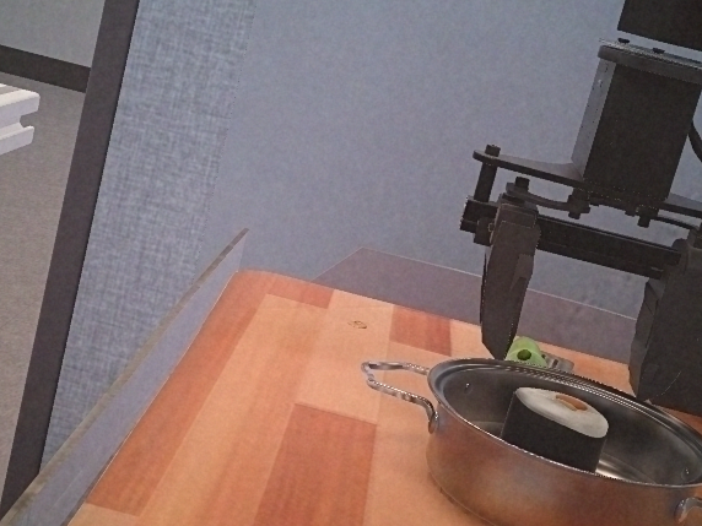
Depth check: which is nearer the camera, the silver metal pot at 644,487 or the surface at 282,341?
The silver metal pot at 644,487.
Calculate the distance from the silver metal pot at 644,487 to the surface at 219,114.
39.6cm.
Judging from the image, how far is the surface at 5,470 from the surface at 282,341?
106.6cm.
Compute the depth of the surface at 5,470 in camera coordinates.
145.8cm.
I'd like the distance from the camera to the surface at 614,204.
40.0cm.
From the camera's point of view, how much farther is the surface at 646,323 than the surface at 533,492?
5.5cm.
